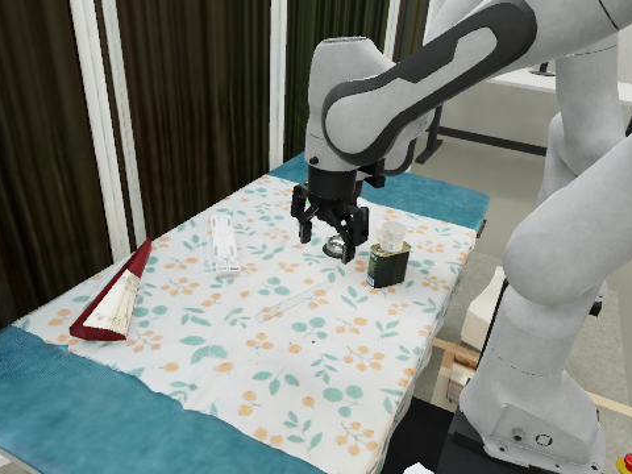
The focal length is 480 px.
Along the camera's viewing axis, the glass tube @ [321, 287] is 1052 millimeters out.
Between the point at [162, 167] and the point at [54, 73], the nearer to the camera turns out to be the point at [54, 73].
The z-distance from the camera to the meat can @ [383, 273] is 1068 millimeters.
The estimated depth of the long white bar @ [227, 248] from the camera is 1177 millimeters.
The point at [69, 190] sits 1215 millimeters from the camera.
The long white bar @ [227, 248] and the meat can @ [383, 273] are 389 millimeters apart.
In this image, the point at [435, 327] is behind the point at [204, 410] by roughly 227 millimeters.
